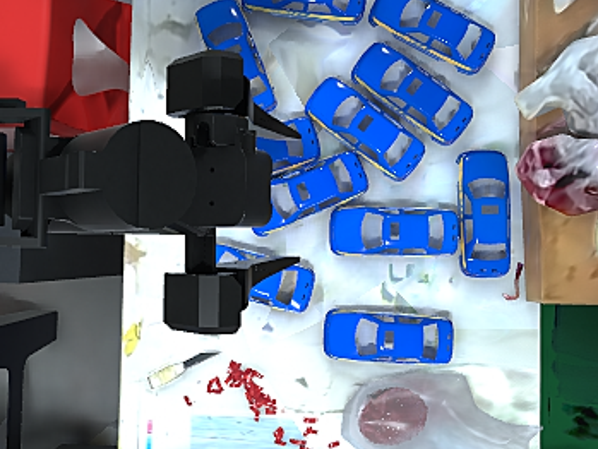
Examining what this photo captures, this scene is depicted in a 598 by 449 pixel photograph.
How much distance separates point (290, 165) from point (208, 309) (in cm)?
35.4

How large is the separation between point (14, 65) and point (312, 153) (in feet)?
1.721

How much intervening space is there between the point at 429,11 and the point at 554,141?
0.182 metres

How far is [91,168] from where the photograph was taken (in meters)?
0.427

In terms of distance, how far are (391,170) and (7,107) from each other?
48.9 centimetres

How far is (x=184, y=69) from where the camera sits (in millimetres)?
580

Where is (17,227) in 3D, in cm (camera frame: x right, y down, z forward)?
(-15.3, 0.1, 46.8)

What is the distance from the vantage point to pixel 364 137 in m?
0.879

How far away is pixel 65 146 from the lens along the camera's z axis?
475mm

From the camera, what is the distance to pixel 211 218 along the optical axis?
0.518 meters

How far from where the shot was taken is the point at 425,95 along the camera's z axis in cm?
88.0

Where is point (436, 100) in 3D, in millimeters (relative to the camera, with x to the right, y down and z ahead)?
(138, -126, 880)

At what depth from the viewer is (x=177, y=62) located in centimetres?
58.9

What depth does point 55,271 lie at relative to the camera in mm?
1052

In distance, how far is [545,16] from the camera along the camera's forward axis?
0.873 metres

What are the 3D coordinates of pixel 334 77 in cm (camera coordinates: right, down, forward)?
(3.7, -15.4, 90.9)
